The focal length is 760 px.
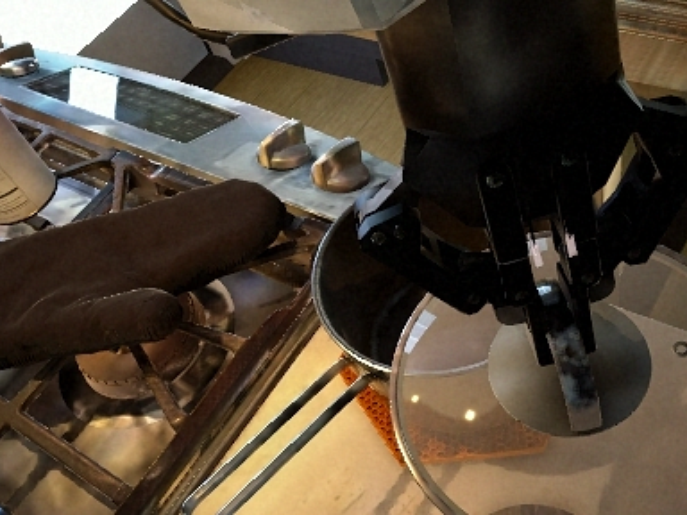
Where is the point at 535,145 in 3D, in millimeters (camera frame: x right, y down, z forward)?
(65, -38, 252)

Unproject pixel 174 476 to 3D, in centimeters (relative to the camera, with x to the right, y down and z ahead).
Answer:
(-12.0, 15.6, 54.2)

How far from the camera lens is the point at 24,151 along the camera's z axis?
0.711 m

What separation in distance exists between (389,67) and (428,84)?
1.9 cm

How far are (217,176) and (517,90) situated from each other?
0.527 metres

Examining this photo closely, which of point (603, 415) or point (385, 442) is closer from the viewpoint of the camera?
point (603, 415)

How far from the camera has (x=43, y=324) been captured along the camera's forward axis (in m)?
0.570

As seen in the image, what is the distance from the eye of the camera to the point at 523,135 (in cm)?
25.0

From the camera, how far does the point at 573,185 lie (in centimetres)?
25.6

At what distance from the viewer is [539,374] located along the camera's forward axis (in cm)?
33.7

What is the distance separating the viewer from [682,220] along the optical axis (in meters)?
1.529

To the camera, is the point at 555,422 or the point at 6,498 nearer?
the point at 555,422

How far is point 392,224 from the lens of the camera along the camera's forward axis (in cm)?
26.5

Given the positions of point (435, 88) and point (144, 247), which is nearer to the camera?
point (435, 88)

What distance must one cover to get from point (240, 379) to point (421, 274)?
0.321 metres

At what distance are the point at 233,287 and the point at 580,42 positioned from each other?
1.728 ft

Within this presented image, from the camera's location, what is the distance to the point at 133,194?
0.818m
